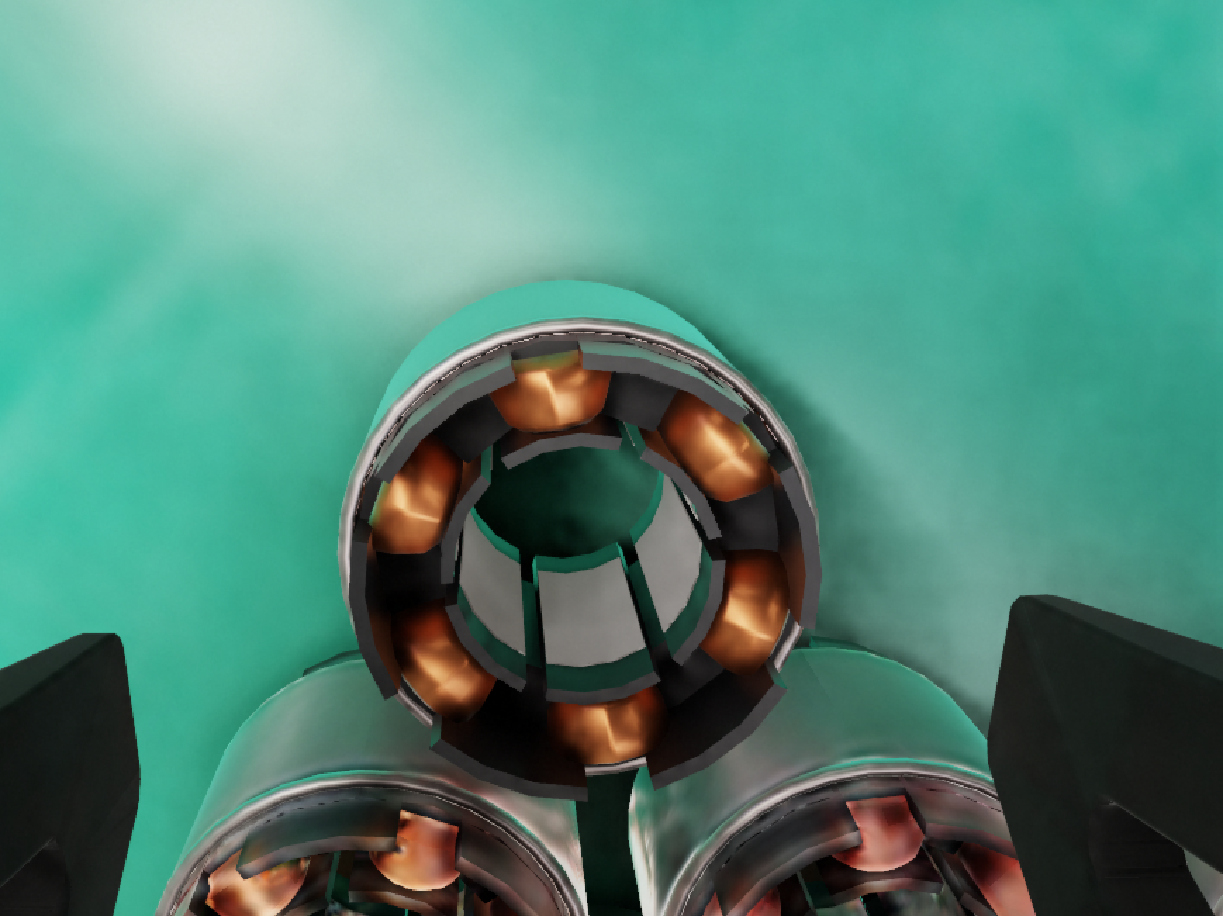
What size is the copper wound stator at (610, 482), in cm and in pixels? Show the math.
Physical span ≈ 4.5 cm
Opposite edges: (482, 780), (682, 318)
Apparent span = sqrt((682 - 482)^2 + (780 - 318)^2) = 503 px
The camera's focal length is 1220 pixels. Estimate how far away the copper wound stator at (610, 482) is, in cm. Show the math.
Depth = focal length * physical span / apparent span = 1220 * 4.5 / 503 = 10.9 cm
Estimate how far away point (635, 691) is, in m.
0.11
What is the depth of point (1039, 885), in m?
0.08
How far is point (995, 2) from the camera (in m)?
0.14
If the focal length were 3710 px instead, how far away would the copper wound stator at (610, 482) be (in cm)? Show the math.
Depth = focal length * physical span / apparent span = 3710 * 4.5 / 503 = 33.2 cm
